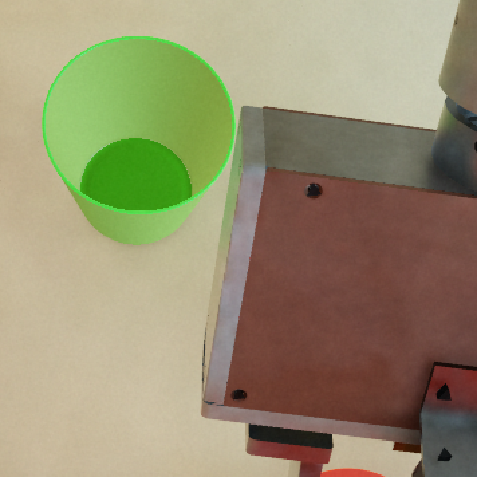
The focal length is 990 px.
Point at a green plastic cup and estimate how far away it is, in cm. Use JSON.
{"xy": [114, 117], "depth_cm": 45.5}
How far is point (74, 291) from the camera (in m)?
0.450
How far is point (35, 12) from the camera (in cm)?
49.1
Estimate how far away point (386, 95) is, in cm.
49.5
